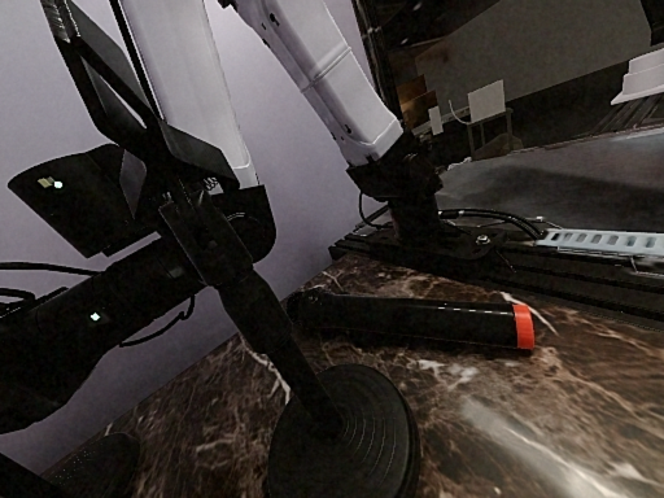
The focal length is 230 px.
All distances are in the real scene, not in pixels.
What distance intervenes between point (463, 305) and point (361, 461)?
13.4 cm

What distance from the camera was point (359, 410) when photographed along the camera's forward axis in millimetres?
167

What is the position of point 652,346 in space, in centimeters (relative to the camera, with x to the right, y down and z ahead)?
(20.9, 6.4, 15.0)

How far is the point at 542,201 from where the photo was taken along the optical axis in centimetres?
34.1

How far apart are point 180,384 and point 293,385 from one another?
0.855 feet

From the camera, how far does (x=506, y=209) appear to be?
361mm

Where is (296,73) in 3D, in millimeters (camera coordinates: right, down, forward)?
(-35, -173, 226)

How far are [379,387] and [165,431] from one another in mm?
240

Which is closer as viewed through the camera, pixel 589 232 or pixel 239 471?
pixel 239 471

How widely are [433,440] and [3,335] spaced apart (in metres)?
0.285

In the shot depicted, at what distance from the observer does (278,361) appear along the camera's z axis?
12.7 centimetres

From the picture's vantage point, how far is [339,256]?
0.493 m

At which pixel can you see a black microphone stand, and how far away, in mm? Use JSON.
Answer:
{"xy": [326, 448], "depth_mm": 153}

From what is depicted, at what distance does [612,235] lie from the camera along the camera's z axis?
236mm

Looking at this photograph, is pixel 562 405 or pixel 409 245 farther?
pixel 409 245

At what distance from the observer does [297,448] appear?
16.1 centimetres

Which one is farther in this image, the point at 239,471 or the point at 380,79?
the point at 380,79

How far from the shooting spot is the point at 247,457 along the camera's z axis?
188 mm
